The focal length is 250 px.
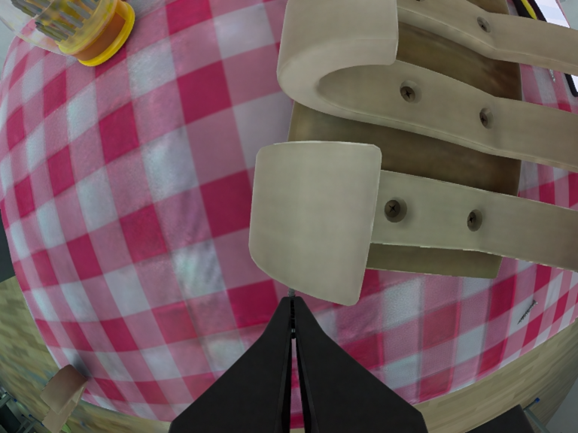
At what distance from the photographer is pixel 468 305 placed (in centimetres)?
13.8

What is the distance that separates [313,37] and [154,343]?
7.51 inches

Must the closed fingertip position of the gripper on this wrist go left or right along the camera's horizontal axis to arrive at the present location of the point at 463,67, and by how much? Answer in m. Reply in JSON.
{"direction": "right", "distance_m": 0.077}

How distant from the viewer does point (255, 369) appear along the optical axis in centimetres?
5.1

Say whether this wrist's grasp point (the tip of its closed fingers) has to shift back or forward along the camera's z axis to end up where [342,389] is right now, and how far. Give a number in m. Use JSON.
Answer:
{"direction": "back", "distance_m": 0.063}

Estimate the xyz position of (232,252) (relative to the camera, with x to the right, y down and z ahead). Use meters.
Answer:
(-0.030, 0.019, 0.133)

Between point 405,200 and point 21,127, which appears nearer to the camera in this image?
point 405,200

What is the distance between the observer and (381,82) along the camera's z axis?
0.072 m

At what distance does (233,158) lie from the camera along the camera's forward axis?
0.411 feet

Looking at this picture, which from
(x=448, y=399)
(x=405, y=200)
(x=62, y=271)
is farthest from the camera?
(x=448, y=399)

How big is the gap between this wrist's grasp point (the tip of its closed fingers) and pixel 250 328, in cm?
5.2

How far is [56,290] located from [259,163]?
0.221 m

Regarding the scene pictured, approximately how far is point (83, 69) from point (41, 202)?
106 mm

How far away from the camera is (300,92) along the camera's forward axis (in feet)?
0.200

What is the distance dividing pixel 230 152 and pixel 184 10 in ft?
0.343

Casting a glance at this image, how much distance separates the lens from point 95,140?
12.2cm

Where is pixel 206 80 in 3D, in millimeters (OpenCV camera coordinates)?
(-45, -75, 119)

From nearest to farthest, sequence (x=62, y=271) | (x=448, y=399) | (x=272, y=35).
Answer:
1. (x=272, y=35)
2. (x=62, y=271)
3. (x=448, y=399)

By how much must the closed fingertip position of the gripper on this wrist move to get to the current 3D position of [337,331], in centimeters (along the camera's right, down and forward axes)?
(2.8, 3.0, 3.5)

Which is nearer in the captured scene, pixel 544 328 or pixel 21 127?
pixel 21 127

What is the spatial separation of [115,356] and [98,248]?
0.314 feet

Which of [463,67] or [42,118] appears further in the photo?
[42,118]

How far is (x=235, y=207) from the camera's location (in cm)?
12.9

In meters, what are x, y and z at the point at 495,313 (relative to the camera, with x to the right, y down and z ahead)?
(0.162, 0.077, 0.139)

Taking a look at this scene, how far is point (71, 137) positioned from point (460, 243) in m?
0.231

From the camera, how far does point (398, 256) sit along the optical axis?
0.302 ft

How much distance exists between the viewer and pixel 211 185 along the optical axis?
12.7 centimetres
